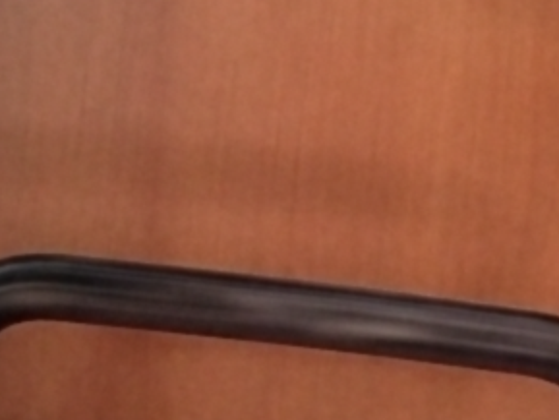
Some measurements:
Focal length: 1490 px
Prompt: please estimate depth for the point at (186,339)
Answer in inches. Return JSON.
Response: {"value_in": 9.6}

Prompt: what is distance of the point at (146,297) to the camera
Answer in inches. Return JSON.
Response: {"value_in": 7.8}

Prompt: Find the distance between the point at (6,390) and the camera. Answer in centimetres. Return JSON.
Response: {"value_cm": 24.4}

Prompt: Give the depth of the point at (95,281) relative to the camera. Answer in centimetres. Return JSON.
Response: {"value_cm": 19.8}

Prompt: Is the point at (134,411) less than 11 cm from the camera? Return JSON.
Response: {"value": false}

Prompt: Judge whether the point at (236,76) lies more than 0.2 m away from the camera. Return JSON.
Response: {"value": true}

